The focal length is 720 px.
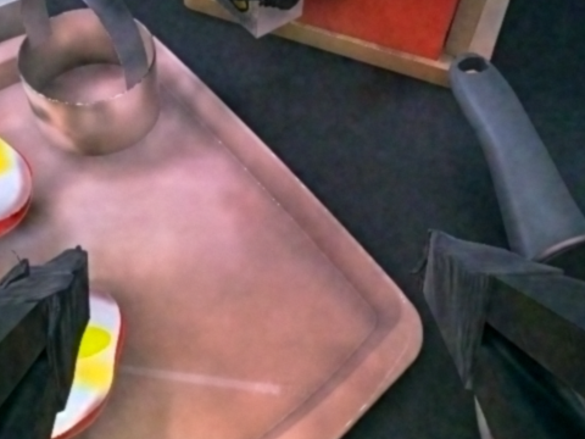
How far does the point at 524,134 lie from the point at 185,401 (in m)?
0.155

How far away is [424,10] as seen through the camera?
313 mm

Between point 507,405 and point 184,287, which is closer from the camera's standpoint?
point 507,405

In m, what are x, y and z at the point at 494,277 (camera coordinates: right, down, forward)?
(0.031, 0.009, 0.117)

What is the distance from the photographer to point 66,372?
4.93 inches

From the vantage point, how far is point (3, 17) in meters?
0.321

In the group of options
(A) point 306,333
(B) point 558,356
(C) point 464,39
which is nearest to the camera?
(B) point 558,356

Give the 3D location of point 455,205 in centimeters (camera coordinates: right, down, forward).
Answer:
(6.6, -0.6, 30.2)

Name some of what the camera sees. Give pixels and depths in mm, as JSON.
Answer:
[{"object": "frying pan", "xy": [536, 216], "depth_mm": 263}, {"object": "metal ring", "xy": [137, 55], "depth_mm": 271}]

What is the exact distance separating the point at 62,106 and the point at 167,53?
66 mm

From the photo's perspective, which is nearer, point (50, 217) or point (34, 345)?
point (34, 345)

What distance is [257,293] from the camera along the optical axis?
0.268 meters

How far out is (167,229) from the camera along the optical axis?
280 mm

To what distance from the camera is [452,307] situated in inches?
5.15

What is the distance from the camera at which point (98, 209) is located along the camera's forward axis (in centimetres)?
28.3

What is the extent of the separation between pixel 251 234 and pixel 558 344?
19.0cm

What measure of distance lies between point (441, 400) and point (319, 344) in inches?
1.78

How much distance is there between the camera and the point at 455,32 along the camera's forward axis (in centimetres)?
32.5
